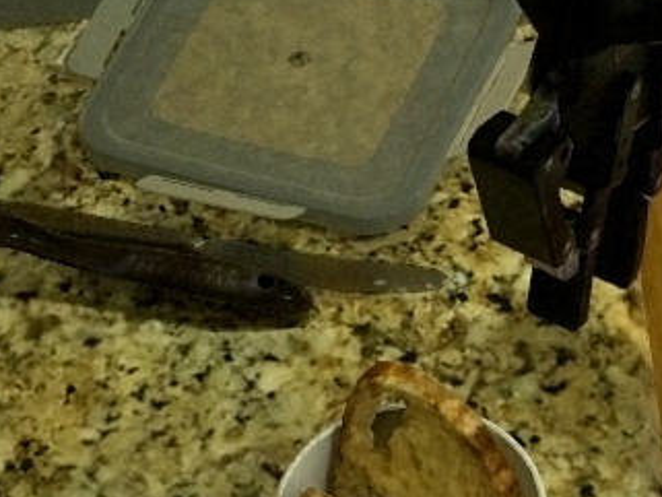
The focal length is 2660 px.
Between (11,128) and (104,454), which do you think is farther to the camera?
(11,128)

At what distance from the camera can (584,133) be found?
2.891 feet

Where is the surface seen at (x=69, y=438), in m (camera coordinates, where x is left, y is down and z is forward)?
(0.112, 0.081, 1.138)

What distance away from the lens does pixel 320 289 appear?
46.27 inches

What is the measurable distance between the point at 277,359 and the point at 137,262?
0.078m

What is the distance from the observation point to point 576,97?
33.96 inches

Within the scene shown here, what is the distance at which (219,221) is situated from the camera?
121.0cm

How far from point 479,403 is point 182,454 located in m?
0.128

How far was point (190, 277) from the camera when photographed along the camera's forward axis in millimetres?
1167

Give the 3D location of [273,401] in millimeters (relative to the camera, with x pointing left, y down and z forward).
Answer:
(25, 65, 1140)

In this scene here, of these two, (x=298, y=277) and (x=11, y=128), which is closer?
(x=298, y=277)

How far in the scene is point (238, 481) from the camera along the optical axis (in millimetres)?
1114

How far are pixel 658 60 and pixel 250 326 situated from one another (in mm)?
324

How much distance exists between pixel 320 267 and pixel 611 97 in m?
0.321

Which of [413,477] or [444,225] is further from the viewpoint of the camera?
[444,225]

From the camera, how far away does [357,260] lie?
1.183 m

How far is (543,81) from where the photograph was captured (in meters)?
0.870
